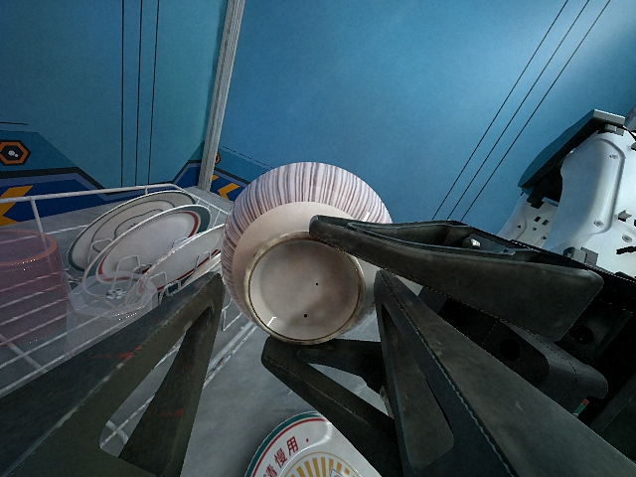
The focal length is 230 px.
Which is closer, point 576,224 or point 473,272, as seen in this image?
point 473,272

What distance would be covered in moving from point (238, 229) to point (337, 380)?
1.116 feet

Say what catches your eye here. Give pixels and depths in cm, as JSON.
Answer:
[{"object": "white dish rack", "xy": [38, 222], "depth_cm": 30.6}]

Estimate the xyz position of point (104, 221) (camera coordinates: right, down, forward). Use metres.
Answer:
(-0.274, -0.022, 0.302)

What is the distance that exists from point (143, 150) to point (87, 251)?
1.250ft

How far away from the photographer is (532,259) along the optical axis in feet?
0.238

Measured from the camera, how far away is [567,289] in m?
0.059

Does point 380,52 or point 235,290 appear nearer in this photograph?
point 235,290

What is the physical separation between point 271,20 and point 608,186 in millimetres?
790

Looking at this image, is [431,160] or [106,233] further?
[431,160]

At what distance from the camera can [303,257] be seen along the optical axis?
0.100 metres

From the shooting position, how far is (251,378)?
317 mm

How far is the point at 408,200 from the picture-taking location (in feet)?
2.365

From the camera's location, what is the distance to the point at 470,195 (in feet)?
2.230

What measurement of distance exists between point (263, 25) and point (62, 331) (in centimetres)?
79.9

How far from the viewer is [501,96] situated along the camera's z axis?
0.588m

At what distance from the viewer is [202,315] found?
0.298 ft

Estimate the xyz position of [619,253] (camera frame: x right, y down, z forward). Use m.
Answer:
(0.221, 0.011, 0.172)
